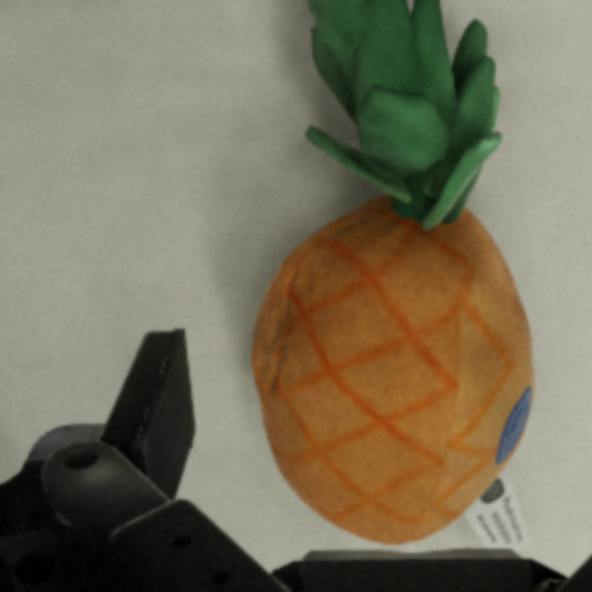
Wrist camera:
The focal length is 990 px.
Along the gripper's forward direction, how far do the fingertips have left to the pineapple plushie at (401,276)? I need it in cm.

4.7 cm

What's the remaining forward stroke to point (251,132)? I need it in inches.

4.5 in

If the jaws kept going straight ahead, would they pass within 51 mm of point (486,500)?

no

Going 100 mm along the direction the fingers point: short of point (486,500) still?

no

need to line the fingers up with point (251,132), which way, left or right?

left

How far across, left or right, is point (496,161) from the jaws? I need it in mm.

31 mm right

